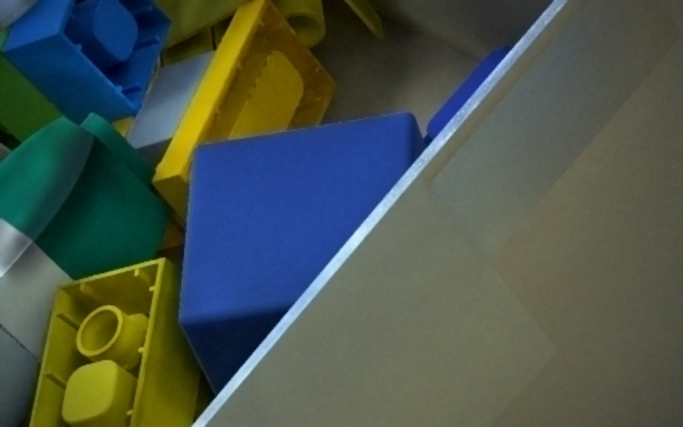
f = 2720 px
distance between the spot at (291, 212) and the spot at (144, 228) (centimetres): 6
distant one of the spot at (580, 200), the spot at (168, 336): spot at (168, 336)
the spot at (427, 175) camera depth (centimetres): 50
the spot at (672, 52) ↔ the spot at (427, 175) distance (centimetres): 6
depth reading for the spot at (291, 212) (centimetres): 59
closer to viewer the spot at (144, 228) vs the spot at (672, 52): spot at (672, 52)
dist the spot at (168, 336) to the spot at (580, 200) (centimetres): 12
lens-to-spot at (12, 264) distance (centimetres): 62
